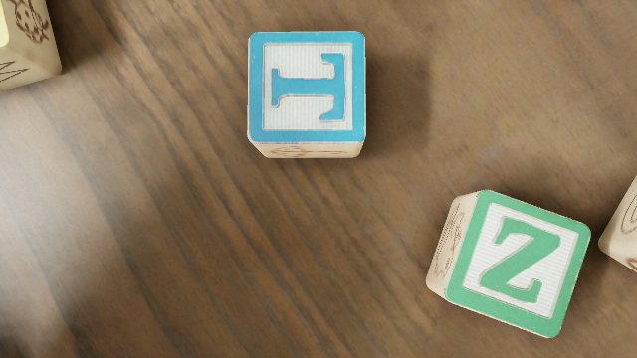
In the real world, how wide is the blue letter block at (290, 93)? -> 1.2 inches
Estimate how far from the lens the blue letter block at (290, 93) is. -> 5.9 inches
